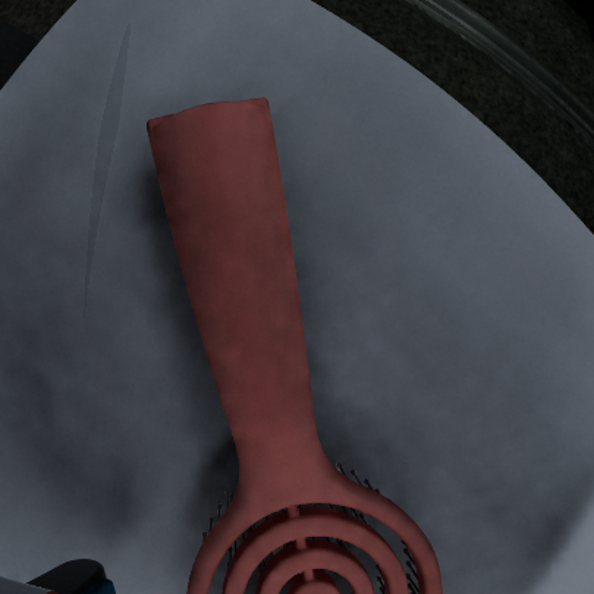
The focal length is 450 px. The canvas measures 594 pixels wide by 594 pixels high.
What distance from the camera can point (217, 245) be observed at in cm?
10.2

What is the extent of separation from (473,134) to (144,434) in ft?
0.503

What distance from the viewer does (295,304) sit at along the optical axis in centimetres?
11.2

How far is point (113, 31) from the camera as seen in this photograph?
133mm

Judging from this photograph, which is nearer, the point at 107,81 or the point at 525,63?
the point at 107,81

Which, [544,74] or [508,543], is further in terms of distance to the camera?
[544,74]

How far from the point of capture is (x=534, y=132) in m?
0.863

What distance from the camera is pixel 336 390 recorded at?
140mm

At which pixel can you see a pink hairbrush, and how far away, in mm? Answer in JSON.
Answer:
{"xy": [258, 302], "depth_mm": 106}

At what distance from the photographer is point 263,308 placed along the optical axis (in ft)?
0.349

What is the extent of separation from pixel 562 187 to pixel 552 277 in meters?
0.915

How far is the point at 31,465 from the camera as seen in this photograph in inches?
5.18

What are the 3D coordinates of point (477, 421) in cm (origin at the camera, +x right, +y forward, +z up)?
(6.4, 14.4, -4.3)

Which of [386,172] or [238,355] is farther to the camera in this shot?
[386,172]

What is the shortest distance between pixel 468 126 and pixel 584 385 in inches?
4.23

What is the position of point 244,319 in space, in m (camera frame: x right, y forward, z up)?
(-0.013, 0.106, -0.005)

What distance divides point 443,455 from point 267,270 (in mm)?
92

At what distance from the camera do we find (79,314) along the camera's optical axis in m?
0.133
